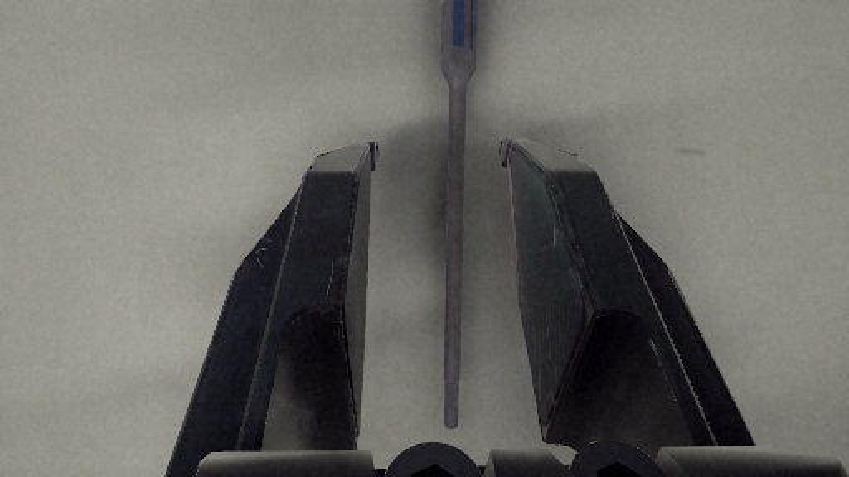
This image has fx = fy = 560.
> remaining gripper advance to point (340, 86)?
~1.6 cm
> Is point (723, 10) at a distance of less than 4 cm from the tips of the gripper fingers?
no
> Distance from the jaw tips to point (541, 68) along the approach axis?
~1.9 cm
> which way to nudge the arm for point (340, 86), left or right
left
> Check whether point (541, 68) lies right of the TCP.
yes
